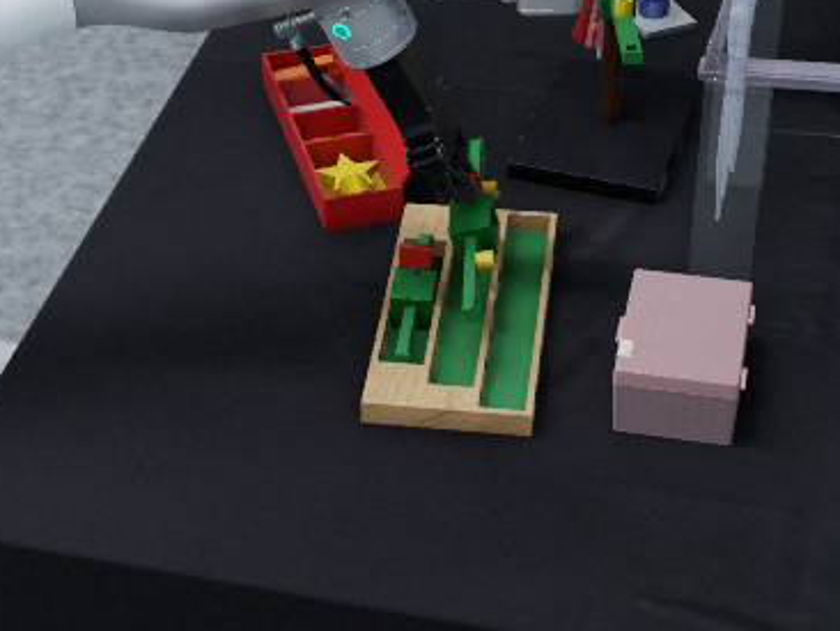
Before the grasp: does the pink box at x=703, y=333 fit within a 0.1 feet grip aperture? No.
